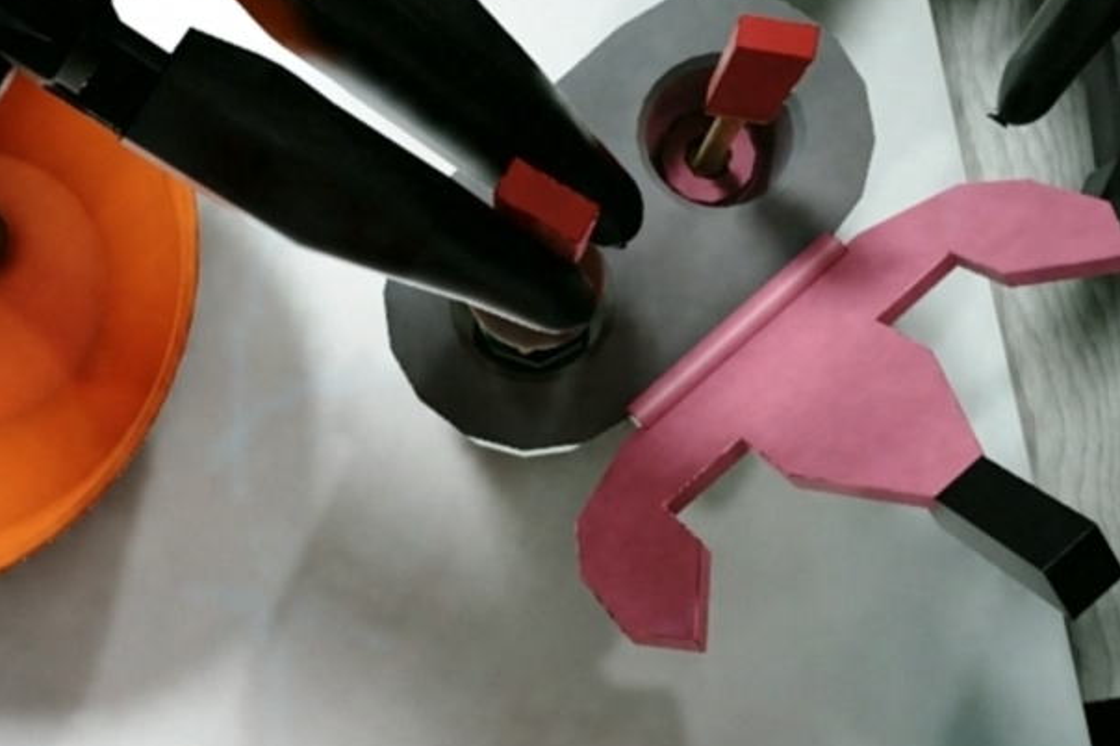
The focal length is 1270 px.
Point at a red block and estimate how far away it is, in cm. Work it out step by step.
Pixel: (531, 188)
Edge pixels: (499, 183), (589, 237)
Size in pixels = sqrt((589 - 499)^2 + (237 - 183)^2) = 105 px
True size: about 1.3 cm
Distance = focal length * true size / size in pixels = 1270 * 1.3 / 105 = 15.7 cm
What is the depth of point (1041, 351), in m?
0.35
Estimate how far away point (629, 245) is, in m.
0.25
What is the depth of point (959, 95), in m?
0.36
